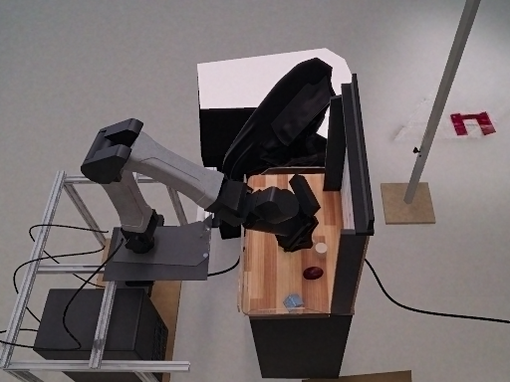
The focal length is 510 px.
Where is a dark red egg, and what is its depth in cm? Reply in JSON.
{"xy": [316, 271], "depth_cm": 119.3}
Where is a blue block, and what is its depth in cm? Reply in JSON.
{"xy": [290, 299], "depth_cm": 115.5}
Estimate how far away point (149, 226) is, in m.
1.166
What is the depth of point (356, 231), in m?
0.847
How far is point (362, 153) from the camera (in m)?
0.898
